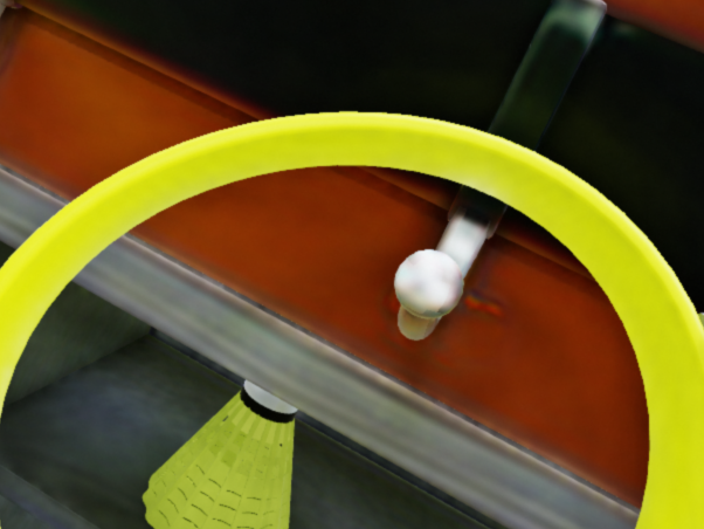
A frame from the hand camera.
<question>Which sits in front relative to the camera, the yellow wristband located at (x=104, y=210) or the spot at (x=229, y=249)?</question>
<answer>the yellow wristband located at (x=104, y=210)</answer>
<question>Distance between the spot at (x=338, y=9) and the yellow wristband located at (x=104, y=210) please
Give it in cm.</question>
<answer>4.6 centimeters</answer>
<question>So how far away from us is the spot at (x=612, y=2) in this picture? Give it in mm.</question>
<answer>90 millimeters</answer>
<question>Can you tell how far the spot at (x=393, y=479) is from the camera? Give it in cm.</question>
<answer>38.2 centimeters</answer>
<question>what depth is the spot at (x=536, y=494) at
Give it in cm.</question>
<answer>10.3 centimeters</answer>
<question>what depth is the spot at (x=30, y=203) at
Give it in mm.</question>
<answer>116 millimeters</answer>
